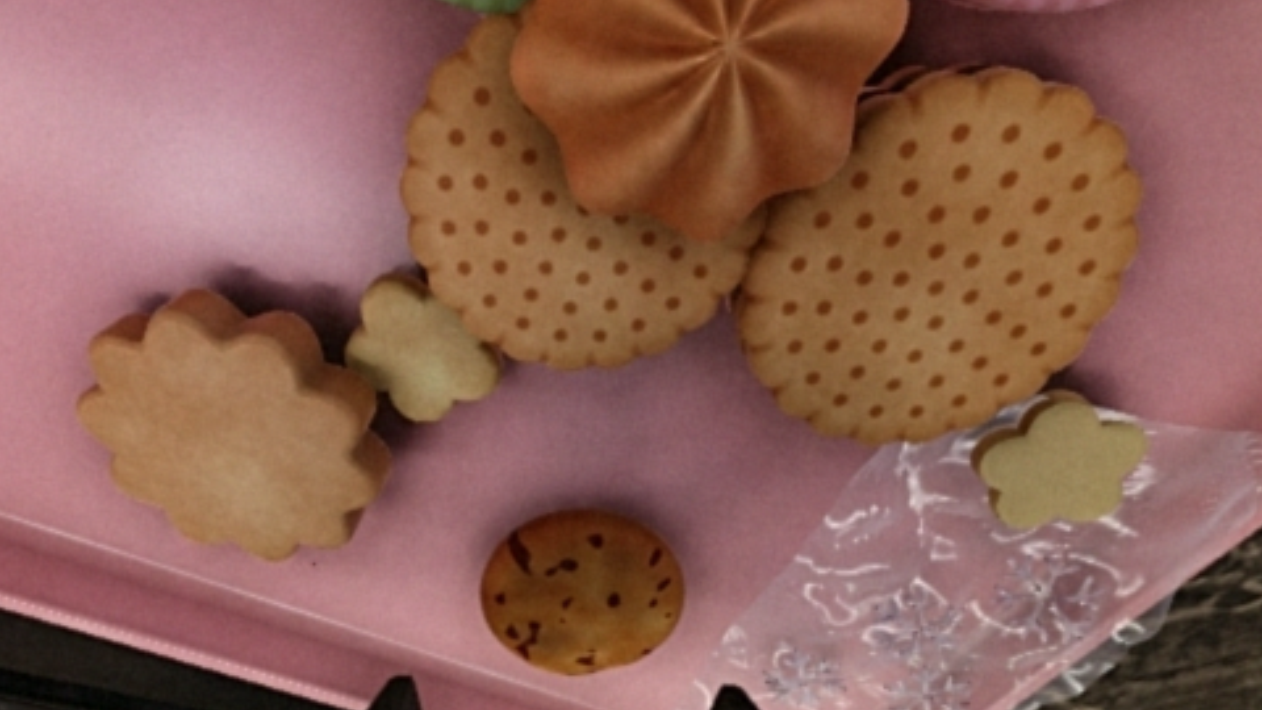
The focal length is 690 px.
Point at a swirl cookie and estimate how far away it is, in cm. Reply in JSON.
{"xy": [753, 51], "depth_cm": 5.8}
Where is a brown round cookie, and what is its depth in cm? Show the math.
Pixel: (537, 585)
Endpoints: (481, 612), (680, 569)
Span in the image = √((680 − 481)² + (612 − 569)²) = 204 px
Physical span ≈ 3.5 cm
Distance from the camera = focal length × physical span / span in the image = 690 × 3.5 / 204 = 11.8 cm
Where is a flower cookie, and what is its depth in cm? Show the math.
Pixel: (174, 427)
Endpoints: (92, 385), (391, 469)
Span in the image = √((391 − 92)² + (469 − 385)²) = 311 px
Physical span ≈ 4.1 cm
Distance from the camera = focal length × physical span / span in the image = 690 × 4.1 / 311 = 9.1 cm
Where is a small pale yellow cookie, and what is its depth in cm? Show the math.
Pixel: (443, 353)
Endpoints: (360, 303), (473, 399)
Span in the image = √((473 − 360)² + (399 − 303)²) = 148 px
Physical span ≈ 2.0 cm
Distance from the camera = focal length × physical span / span in the image = 690 × 2.0 / 148 = 9.3 cm
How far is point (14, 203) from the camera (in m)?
0.088
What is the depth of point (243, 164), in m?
0.086
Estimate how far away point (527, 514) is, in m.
0.116
